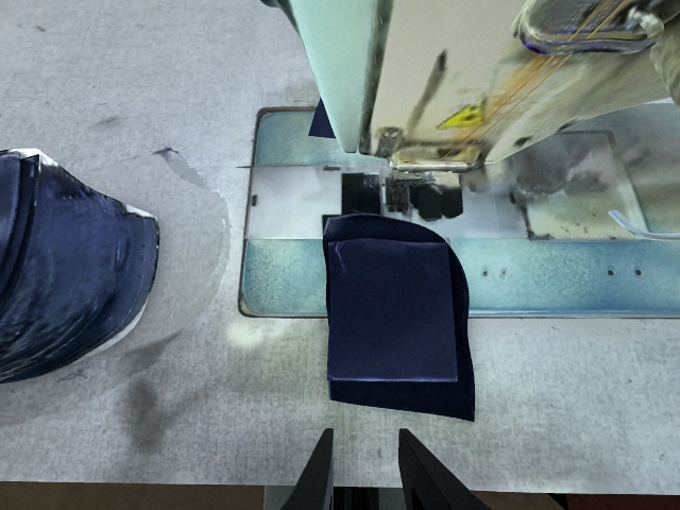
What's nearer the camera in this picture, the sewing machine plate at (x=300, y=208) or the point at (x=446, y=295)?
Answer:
point at (x=446, y=295)
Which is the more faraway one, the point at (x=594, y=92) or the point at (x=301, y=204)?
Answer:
point at (x=301, y=204)
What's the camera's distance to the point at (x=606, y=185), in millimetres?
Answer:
187
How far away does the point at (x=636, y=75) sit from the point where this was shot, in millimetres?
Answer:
57
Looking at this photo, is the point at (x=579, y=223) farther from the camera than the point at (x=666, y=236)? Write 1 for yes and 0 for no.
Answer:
1
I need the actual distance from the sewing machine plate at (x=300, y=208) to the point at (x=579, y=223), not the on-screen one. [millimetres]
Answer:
224
